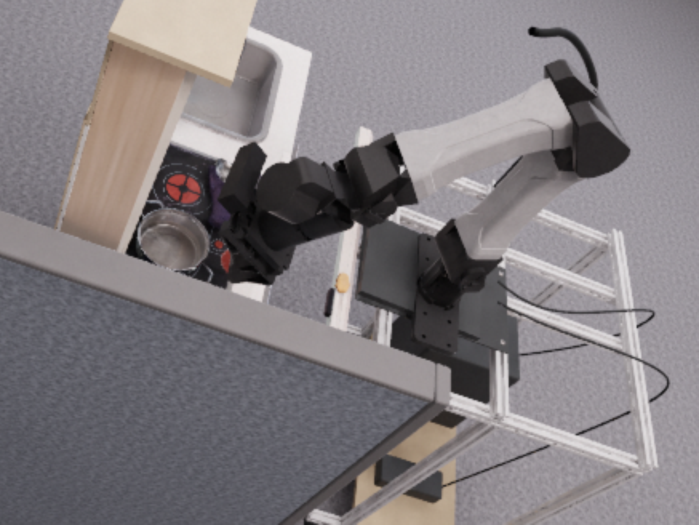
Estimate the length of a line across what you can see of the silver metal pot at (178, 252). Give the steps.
Real size ≈ 10.1 cm
Opposite edges: (139, 227), (209, 251)
Size in pixels = √((209 − 139)² + (251 − 227)²) = 74 px
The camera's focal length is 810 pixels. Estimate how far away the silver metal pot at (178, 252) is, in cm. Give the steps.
Depth = focal length × real size / size in pixels = 810 × 10.1 / 74 = 110.6 cm
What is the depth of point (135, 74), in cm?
74.3
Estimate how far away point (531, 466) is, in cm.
192.7
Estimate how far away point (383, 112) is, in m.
2.476
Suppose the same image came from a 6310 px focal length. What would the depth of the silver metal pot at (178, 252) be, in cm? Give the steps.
Depth = focal length × real size / size in pixels = 6310 × 10.1 / 74 = 861.2 cm
